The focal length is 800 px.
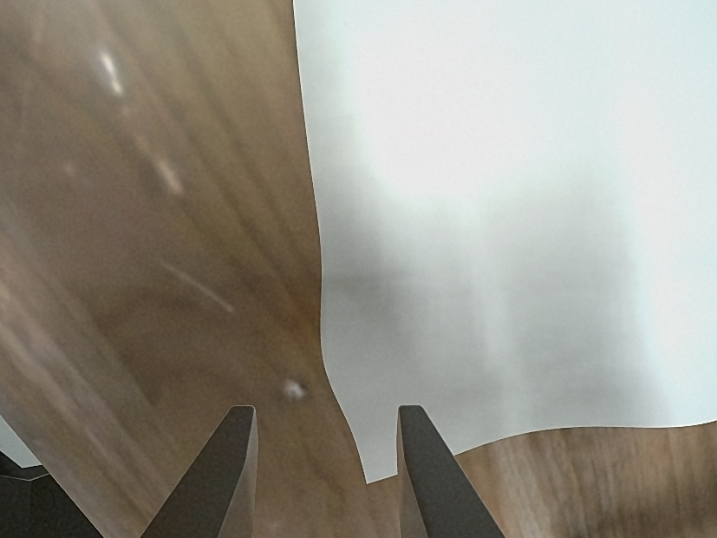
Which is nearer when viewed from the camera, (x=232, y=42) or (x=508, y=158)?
(x=232, y=42)

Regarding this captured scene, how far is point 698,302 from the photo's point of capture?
0.23 metres

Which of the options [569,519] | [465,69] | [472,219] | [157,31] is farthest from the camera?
[569,519]

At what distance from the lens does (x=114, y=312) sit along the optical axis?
0.595 feet

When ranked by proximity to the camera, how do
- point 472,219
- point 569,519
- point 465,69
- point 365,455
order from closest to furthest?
1. point 465,69
2. point 472,219
3. point 365,455
4. point 569,519

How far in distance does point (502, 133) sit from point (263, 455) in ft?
0.35

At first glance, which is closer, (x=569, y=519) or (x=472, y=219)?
(x=472, y=219)

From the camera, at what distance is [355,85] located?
167mm

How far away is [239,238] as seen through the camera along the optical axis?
181 millimetres

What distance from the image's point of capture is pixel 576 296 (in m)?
0.22

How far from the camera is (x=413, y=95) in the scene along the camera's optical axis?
0.17 metres

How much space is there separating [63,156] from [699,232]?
0.16 meters

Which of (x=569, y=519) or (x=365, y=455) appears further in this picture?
(x=569, y=519)

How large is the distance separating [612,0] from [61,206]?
0.13 m

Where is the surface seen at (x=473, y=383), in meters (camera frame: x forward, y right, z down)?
(0.224, 0.032, 0.032)

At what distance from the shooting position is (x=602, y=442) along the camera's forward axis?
0.832 feet

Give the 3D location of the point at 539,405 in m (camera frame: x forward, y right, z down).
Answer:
(0.233, 0.052, 0.039)

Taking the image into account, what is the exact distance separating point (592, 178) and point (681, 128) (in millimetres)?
25

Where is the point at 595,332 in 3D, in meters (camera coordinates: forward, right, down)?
(0.227, 0.067, 0.018)

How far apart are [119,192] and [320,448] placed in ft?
0.31

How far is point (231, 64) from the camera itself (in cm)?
16.0

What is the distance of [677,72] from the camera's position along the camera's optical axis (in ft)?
0.62

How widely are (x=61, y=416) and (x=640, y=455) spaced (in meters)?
0.18
